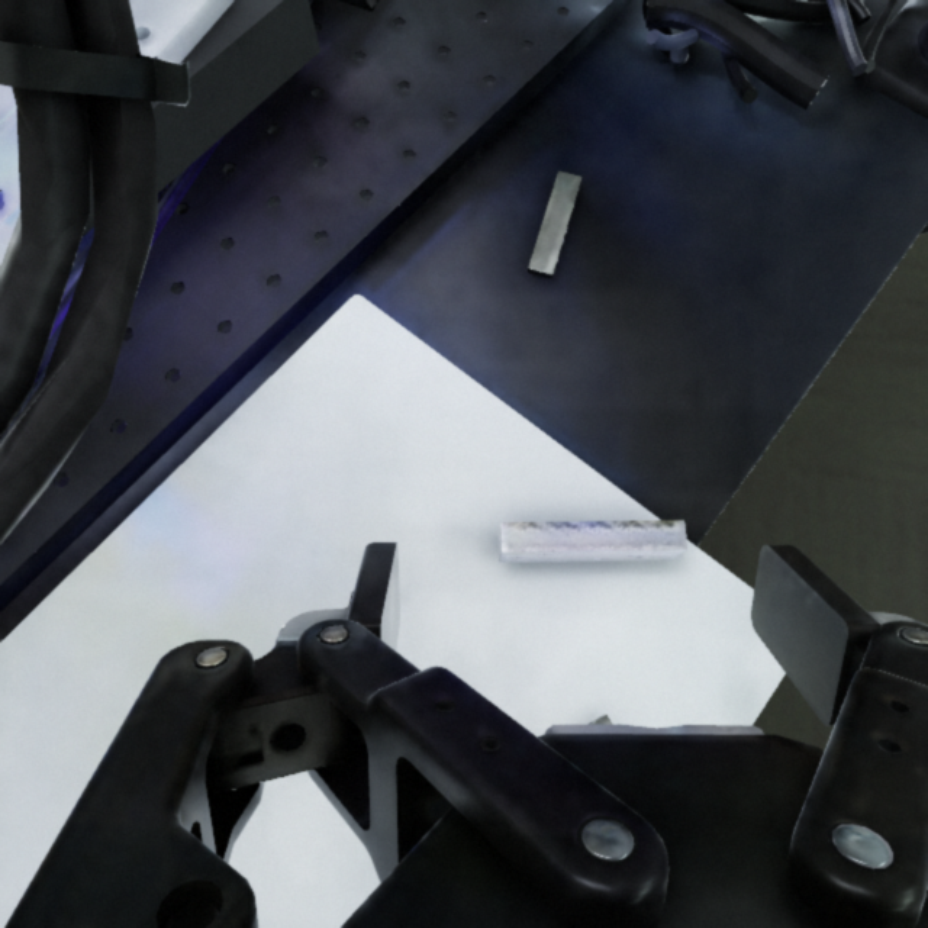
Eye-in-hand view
Is the spot at (232, 444) left or right of the robot hand? Tell me briefly.

Should be left.

In the photo, does the spot at (321, 606) appear to the left of the hand?

Yes.

Give me the in-plane correction for aiming the gripper at the spot at (325, 350). Give it in centimeters. Answer in a sentence.

Move 7.7 cm to the left and 3.6 cm up.

In this camera frame, is the grey metal bar located at (563, 192) above or below where the gripper is pointing, i.e. should it move up or down? Tell me briefly.

Up, as the camera sees it.

How far above or below the gripper's pointing line does the spot at (232, 444) sit in the in-hand camera in centimeters? Answer in a sentence.

Offset is 0.6 cm up.

How far must the fingertips go to be at the grey metal block located at (560, 535) in centimeters? Answer in a sentence.

It measures 4.8 cm.

